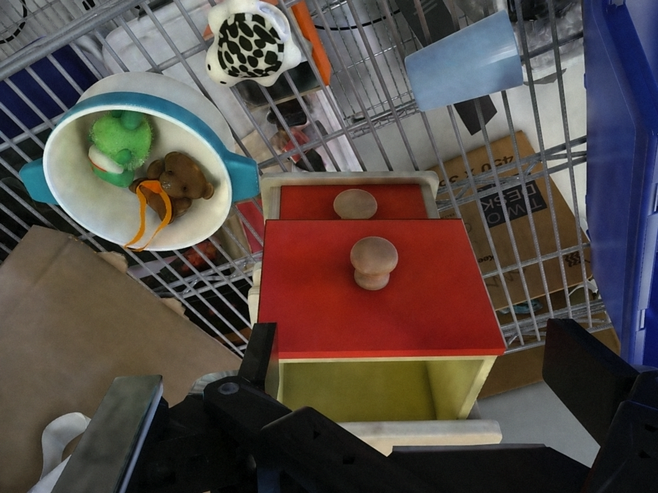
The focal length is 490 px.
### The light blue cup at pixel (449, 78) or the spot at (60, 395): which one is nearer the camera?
The light blue cup at pixel (449, 78), it seems.

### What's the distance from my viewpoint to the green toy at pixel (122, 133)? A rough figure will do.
The depth is 35 centimetres.

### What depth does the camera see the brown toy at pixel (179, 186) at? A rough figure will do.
About 38 centimetres from the camera.

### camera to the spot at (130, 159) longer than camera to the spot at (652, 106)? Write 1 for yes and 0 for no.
1

